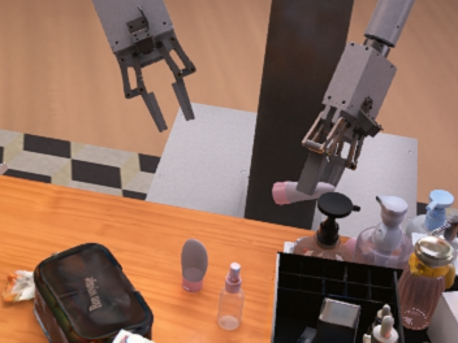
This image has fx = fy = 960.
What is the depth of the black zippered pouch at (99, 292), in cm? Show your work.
True size ≈ 14.5 cm
Edge pixels: (35, 292), (140, 292)
Size in the image = 140 - 35 = 105 px
Distance from the camera = focal length * true size / size in the image = 960 * 14.5 / 105 = 132.6 cm
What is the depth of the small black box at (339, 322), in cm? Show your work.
True size ≈ 4.4 cm
Edge pixels: (317, 319), (357, 326)
Size in the image = sqrt((357 - 317)^2 + (326 - 319)^2) = 41 px
Distance from the camera = focal length * true size / size in the image = 960 * 4.4 / 41 = 103.0 cm
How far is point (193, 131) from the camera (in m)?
2.254
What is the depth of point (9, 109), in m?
3.042
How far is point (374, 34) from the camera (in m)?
1.323
